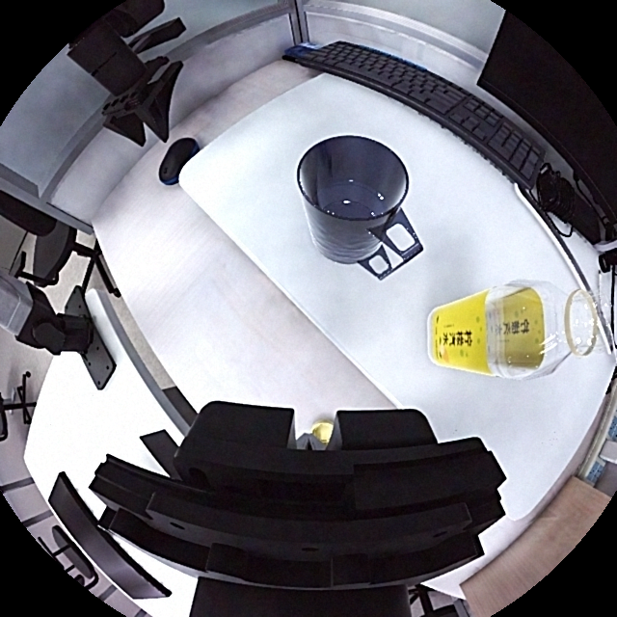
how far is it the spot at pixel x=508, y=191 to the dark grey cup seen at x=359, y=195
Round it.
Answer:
Straight line: 23 centimetres.
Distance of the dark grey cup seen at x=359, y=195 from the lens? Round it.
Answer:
I'd estimate 20 centimetres.
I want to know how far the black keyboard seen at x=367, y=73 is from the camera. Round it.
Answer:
About 25 centimetres.
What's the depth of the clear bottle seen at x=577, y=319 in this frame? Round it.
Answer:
6 centimetres, roughly.
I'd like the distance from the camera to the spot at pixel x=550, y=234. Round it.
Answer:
The spot at pixel x=550, y=234 sits about 20 centimetres away.
